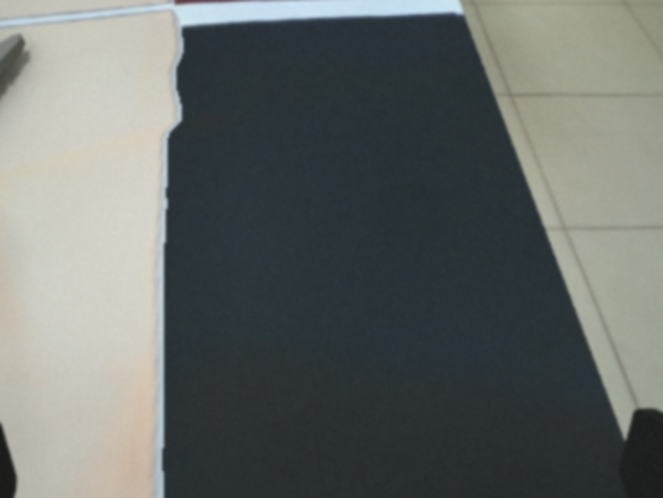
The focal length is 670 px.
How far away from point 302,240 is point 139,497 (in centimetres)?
10.1

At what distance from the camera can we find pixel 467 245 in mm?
240

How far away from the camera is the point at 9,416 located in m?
0.189

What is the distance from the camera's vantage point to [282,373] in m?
0.203

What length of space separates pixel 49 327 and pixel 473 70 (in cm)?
21.4

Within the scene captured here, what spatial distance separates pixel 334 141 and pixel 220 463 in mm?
141

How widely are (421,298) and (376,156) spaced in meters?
0.072

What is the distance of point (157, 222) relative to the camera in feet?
0.792

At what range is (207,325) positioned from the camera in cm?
21.3

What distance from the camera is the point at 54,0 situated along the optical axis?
34.3cm

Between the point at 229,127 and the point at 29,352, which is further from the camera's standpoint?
the point at 229,127

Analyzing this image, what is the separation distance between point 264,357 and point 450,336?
58 mm

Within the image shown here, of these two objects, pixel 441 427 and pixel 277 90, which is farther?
pixel 277 90

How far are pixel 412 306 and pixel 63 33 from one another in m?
0.225

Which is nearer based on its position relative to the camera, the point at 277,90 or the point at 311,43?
the point at 277,90

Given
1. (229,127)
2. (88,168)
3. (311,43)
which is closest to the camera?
(88,168)

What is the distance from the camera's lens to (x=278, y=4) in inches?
13.70

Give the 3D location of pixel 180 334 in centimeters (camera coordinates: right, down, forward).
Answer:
(-4.7, 2.7, 21.1)

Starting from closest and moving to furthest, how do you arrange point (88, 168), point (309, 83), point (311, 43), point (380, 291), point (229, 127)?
point (380, 291) < point (88, 168) < point (229, 127) < point (309, 83) < point (311, 43)

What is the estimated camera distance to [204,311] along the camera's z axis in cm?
21.7

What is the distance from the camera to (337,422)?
0.193 metres

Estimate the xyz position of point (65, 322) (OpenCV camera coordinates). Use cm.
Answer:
(-8.5, 2.3, 21.1)

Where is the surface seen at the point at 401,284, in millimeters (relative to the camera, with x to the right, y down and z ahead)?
(23, 12, 228)
